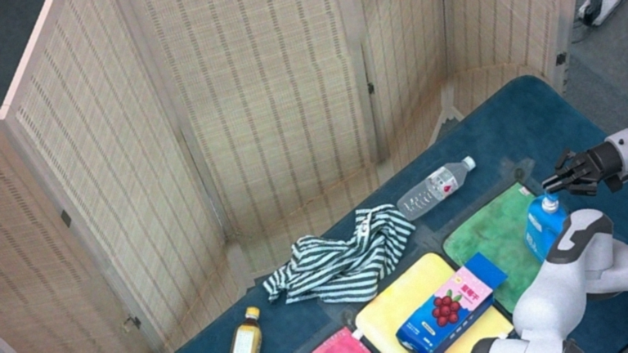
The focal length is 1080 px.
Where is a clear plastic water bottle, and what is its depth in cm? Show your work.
Position in the image: (408, 204)
Edges: (401, 213), (467, 164)
Apparent span = √((467 − 401)² + (213 − 164)²) = 82 px
Real span ≈ 21.2 cm
Depth = focal length × real span ÷ apparent span = 1080 × 21.2 ÷ 82 = 279.2 cm
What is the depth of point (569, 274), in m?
2.006
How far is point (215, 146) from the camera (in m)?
2.871
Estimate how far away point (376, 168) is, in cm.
317.5
